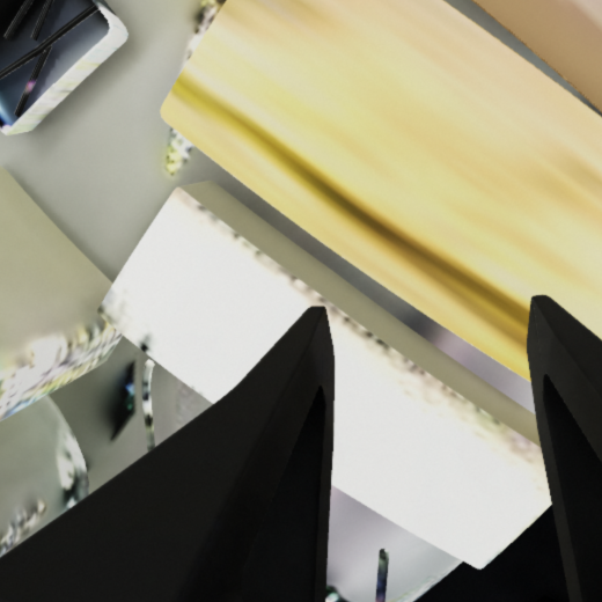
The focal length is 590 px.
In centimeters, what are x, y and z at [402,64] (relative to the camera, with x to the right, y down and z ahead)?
(2.5, -6.0, 13.8)

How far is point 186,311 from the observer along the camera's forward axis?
0.175 metres

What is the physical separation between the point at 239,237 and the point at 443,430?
0.268 ft

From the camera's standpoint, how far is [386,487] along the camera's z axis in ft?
0.586

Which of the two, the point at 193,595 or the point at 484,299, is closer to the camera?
the point at 193,595

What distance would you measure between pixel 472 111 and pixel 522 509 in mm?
125

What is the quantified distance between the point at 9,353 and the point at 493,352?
0.424 feet

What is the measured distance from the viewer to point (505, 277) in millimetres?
148

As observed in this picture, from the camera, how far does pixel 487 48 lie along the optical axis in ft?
0.436

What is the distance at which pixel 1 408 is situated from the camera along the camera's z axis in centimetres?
15.0

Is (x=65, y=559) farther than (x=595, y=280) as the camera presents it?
No

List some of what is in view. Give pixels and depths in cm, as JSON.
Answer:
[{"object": "light yellow block", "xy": [424, 149], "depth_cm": 14.3}]

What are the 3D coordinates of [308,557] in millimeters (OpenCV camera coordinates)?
(-1, 42, 90)

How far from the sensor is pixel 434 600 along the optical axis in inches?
32.22

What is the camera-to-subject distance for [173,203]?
16.7 centimetres

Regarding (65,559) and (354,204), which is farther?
(354,204)

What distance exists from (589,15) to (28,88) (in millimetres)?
198

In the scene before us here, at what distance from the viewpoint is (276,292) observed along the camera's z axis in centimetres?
16.8
